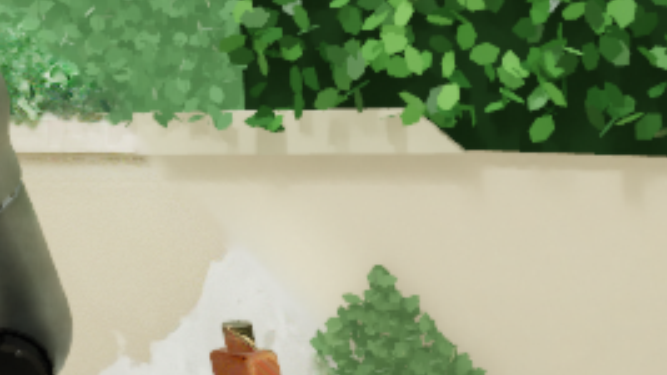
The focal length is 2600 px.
Checking: how far is the point at (236,338) from my camera right now? Measure in centimetres. A rough figure will do.

186 cm

What depth would a depth sensor at the camera report for the point at (348,336)? Measure in centimetres. A rough figure will do.

204 cm

Find the depth of the point at (353,366). Measure in centimetres. A rough figure will do.

205 cm

What depth would a depth sensor at the camera report for the point at (335,368)? Measure in centimetres. A rough figure will do.

206 cm

Please verify whether the lens is less than 290 cm from the point at (38,303).

yes

Tell me the distance between the point at (38,303) and the point at (335,368). Measure in centimetres. A rough figure will do.

52 cm

